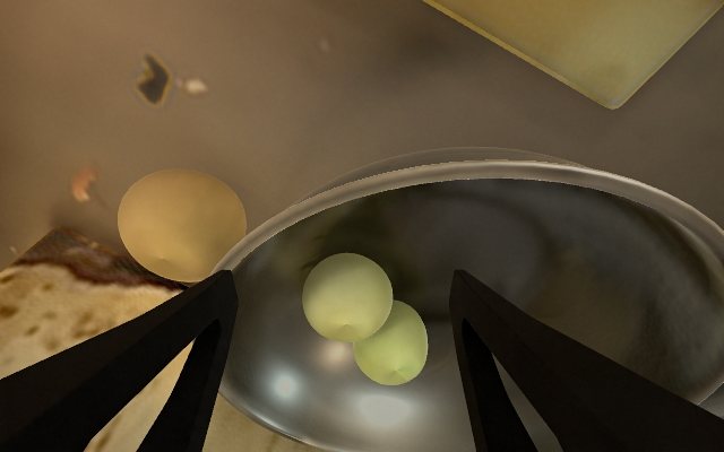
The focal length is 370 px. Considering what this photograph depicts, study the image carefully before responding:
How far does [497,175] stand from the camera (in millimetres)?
110

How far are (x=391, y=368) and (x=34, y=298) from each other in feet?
0.75

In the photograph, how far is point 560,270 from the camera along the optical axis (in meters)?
0.24

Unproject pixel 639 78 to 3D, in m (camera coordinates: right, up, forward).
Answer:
(0.116, 0.061, 0.152)

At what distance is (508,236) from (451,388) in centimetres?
14.2

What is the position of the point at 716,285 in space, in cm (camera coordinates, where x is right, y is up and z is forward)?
(14.5, -2.4, 15.0)

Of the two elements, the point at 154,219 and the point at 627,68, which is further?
the point at 154,219

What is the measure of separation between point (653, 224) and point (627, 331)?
9.3 centimetres

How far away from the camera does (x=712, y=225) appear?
117 mm

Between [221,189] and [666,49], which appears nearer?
[666,49]

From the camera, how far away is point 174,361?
0.833 feet

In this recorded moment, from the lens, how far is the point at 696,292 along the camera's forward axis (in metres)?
0.17

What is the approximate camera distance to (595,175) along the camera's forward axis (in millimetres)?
108

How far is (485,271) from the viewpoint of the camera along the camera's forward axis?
249 millimetres

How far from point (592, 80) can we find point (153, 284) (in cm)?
30.1

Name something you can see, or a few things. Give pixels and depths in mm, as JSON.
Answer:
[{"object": "peeled onion", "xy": [356, 288], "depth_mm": 210}, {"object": "pale tan ball", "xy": [154, 223], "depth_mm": 178}]

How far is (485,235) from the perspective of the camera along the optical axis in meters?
0.23
